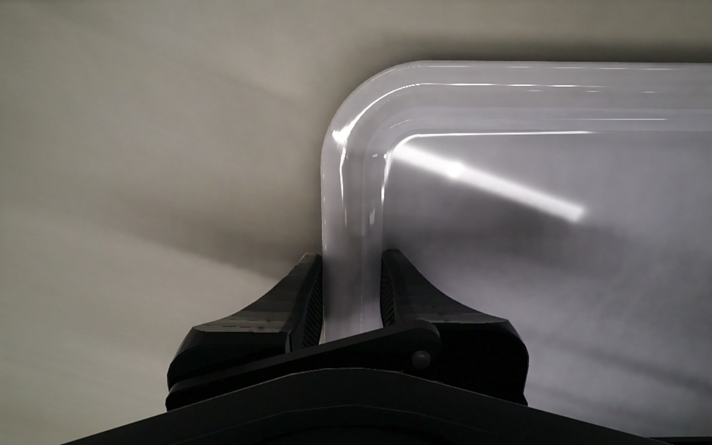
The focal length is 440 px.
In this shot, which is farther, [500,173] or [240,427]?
[500,173]

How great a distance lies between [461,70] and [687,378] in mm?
157

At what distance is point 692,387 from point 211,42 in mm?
228

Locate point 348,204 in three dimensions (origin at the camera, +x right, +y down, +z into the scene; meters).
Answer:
(-0.002, -0.006, 0.139)

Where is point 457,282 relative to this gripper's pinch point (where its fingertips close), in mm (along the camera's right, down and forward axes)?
(38, 1, 2)

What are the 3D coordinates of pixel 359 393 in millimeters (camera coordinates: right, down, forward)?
(0, 25, 64)

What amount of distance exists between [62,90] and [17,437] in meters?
0.175

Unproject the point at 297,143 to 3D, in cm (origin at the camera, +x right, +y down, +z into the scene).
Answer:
(-2.1, -2.9, 16.1)

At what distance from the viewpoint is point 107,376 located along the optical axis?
0.658 ft

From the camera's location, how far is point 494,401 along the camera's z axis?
0.070 metres

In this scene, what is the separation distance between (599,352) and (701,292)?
0.042 meters

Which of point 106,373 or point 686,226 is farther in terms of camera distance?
point 106,373

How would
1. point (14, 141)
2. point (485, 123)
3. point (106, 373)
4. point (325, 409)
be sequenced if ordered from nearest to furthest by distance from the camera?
1. point (325, 409)
2. point (485, 123)
3. point (14, 141)
4. point (106, 373)

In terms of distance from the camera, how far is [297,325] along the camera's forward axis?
0.099 meters

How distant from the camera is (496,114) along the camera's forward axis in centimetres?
13.5

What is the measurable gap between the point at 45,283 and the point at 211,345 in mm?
144

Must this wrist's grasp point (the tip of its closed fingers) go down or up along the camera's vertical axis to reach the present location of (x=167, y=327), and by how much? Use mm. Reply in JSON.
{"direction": "down", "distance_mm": 25}

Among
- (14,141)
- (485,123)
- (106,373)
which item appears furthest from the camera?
(106,373)

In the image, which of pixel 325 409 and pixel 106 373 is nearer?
pixel 325 409

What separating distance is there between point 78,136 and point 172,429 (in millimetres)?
135

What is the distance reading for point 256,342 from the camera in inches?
3.27

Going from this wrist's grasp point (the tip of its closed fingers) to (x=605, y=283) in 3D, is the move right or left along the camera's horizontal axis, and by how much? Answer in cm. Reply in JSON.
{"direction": "right", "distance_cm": 9.2}

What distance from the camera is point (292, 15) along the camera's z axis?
146mm

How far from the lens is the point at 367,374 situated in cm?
6.7

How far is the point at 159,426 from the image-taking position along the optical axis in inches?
2.71

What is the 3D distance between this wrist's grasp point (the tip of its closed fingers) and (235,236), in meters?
0.053

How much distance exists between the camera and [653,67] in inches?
4.85
